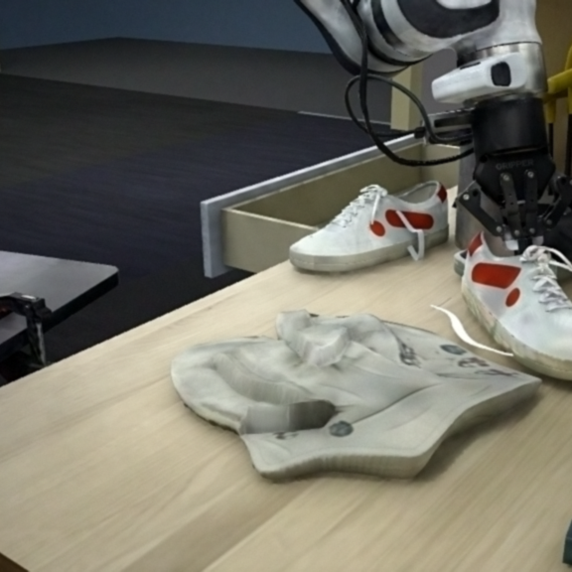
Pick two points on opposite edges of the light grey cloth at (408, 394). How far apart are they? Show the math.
Physical span ~ 29.9 cm
Endpoints: (178, 394), (533, 394)
Span in pixels = 533 - 178 = 355 px
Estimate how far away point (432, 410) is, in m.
0.661
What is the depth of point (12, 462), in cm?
66.5
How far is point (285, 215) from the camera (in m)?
1.674
